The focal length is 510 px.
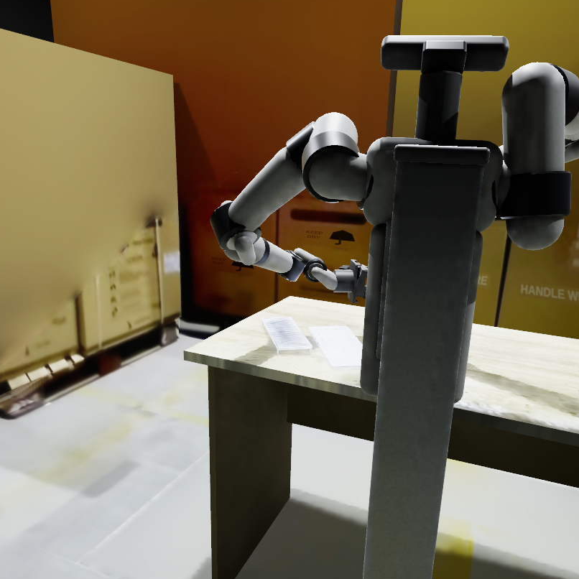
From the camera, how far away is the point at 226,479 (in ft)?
4.50

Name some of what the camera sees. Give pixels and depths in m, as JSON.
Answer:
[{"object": "white wavy tray", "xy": [292, 335], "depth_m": 1.294}, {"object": "translucent plastic lid", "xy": [341, 348], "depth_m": 1.247}]

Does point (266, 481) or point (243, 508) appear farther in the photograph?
point (266, 481)

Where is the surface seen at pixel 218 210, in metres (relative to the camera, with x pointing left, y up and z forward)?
(0.135, 0.150, 0.994)

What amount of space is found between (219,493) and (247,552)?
1.172 ft

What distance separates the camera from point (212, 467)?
1309 mm

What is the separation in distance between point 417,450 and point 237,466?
0.85 metres

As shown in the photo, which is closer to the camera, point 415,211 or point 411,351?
point 415,211

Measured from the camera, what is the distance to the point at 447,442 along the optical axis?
0.68 m

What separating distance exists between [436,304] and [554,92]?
334 mm

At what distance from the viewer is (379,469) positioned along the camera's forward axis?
2.327 feet

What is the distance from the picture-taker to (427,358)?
25.84 inches

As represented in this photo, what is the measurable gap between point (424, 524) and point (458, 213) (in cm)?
44.2

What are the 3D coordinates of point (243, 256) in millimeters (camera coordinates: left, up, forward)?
(90, 65, 1027)

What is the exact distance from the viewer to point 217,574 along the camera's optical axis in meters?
1.39

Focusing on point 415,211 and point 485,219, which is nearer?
point 415,211

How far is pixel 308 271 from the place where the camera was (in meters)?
1.25

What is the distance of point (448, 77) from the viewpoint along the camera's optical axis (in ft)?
2.34
